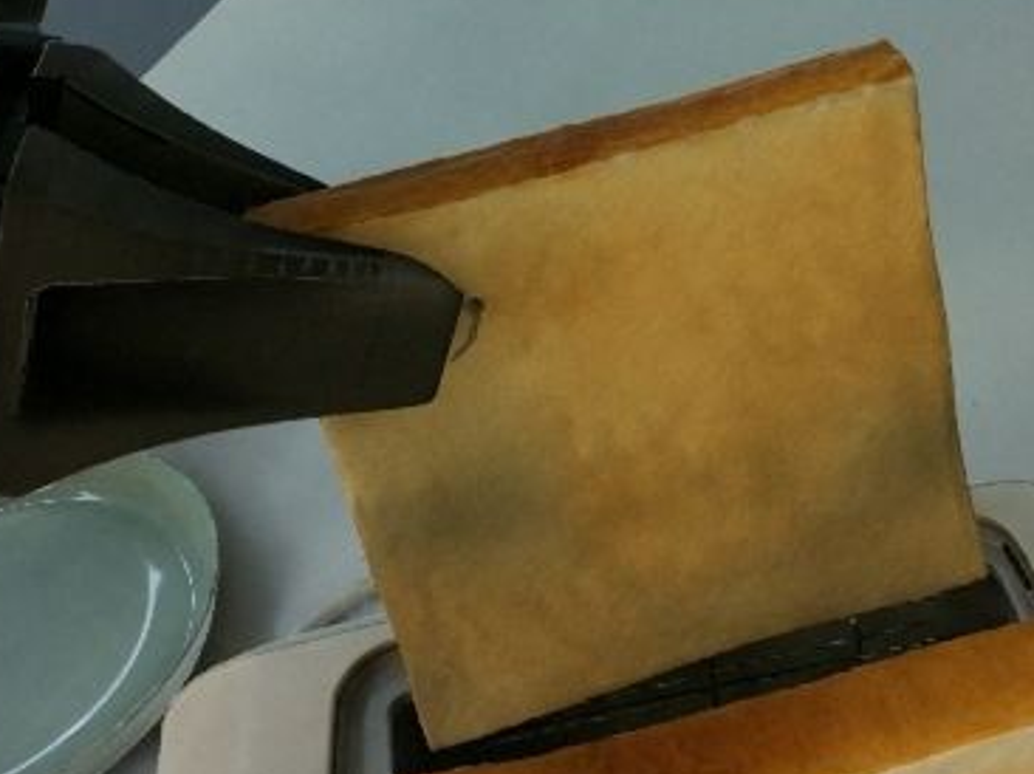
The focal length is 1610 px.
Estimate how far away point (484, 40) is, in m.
0.930
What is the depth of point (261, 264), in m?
0.244
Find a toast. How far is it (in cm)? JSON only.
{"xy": [747, 309], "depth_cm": 27.6}
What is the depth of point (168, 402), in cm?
25.2
